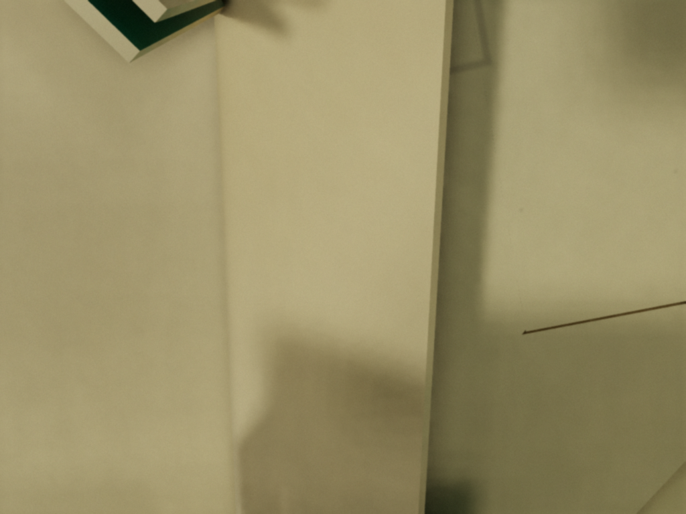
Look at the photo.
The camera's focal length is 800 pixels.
What's the range from the camera to the point at (569, 162)?
=> 0.116 metres
How far is the point at (125, 265) from where the picture was taken?
=> 0.122 metres
distance from camera to the point at (1, 363)?
=> 0.128 metres
Work out how far the point at (380, 19) is from the camera's viewpoint.
=> 0.092 metres
How far is the point at (486, 394) from where the picture was taken?
=> 0.130 metres
